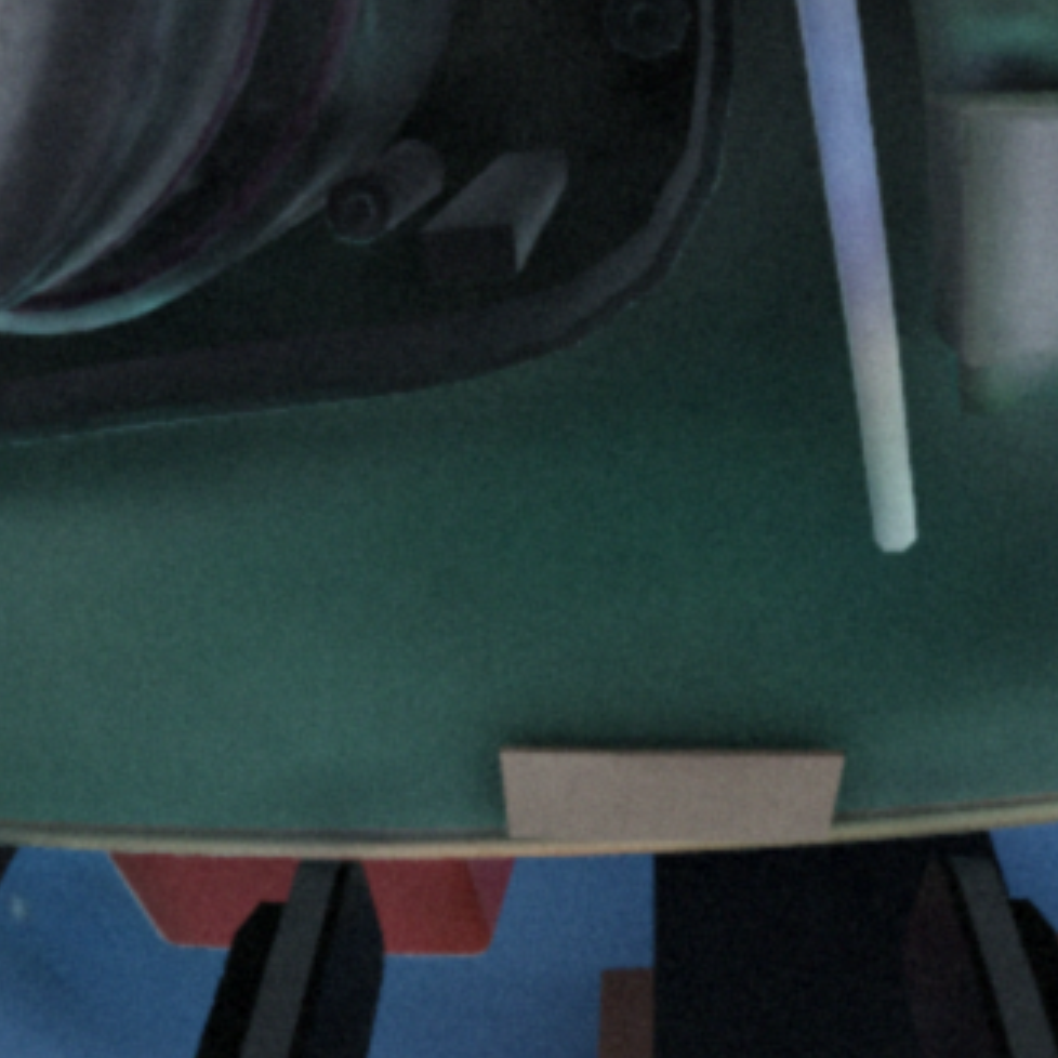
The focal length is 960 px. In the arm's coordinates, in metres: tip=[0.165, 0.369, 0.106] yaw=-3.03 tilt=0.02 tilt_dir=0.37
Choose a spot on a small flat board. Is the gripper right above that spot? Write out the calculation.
Small flat board: pixel (644, 793)
Going straight down, the gripper lands at: (646, 800)
Error right in the image ≈ -0.001 m
Error up in the image ≈ 0.001 m
Image right, in the arm's axes = (cos(yaw), sin(yaw)) = (cos(-3.03), sin(-3.03)) = (-0.994, -0.111)
Image up, in the arm's axes = (-sin(yaw), cos(yaw)) = (0.111, -0.994)
Move = error right × image right + error up × image up = -0.001 × (-0.994, -0.111) + 0.001 × (0.111, -0.994) = (0.001, -0.001) m
Target = tip + move = (0.165, 0.369) + (0.001, -0.001) = (0.166, 0.368) m
Length of the move = √(0.001² + (-0.001)²) = 0.001 m
Lined up (within 0.02 m)? 0.001 < 0.02, so yes
